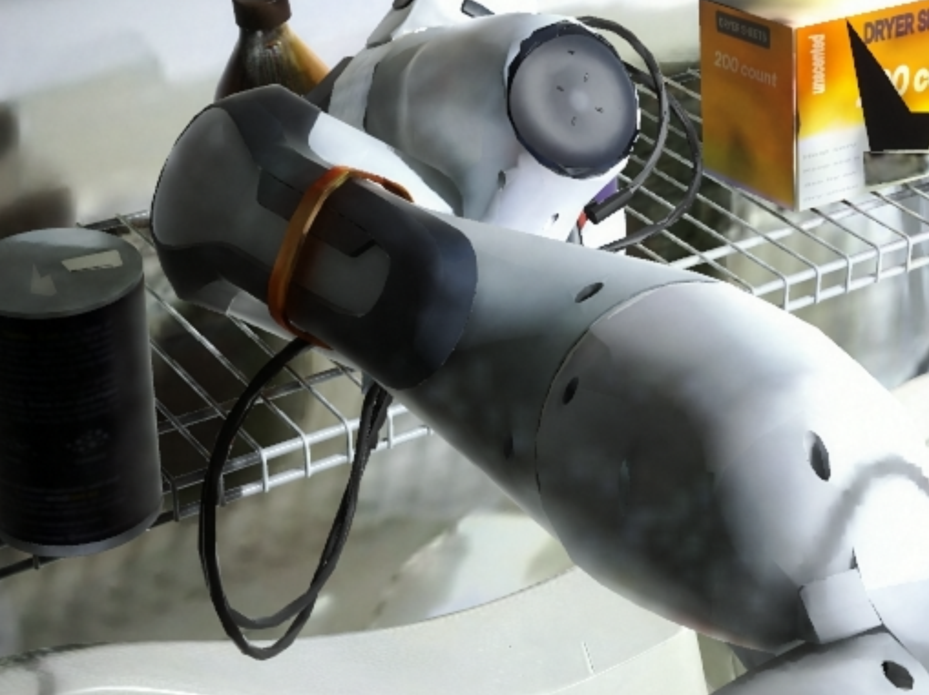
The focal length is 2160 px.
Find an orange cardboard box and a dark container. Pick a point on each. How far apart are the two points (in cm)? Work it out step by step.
Orange cardboard box: pixel (906, 92), depth: about 138.5 cm
Dark container: pixel (75, 352), depth: about 100.1 cm
Difference across the image: about 45.7 cm
Depth difference = 138.5 - 100.1 = 38.4 cm
Straight-line distance = sqrt(difference across the image^2 + depth difference^2) = sqrt(45.7^2 + 38.4^2) = 59.7 cm
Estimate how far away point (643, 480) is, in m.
0.66
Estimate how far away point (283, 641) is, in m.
0.99
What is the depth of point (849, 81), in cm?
135.8
